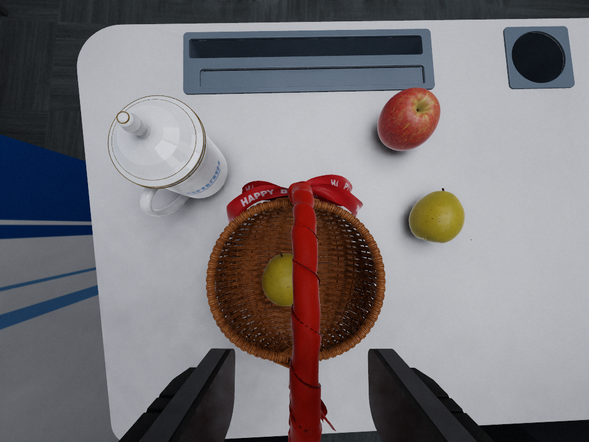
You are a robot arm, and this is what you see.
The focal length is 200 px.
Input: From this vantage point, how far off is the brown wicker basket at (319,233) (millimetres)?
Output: 271 millimetres.
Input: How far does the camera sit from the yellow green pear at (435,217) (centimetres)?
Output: 24.1 centimetres.
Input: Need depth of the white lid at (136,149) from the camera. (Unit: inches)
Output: 6.9 inches.
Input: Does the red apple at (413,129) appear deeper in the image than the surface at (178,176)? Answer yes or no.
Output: Yes.
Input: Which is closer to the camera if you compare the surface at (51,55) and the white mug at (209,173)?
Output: The white mug at (209,173).
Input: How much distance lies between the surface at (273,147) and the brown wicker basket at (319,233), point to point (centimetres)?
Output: 14.4 centimetres.
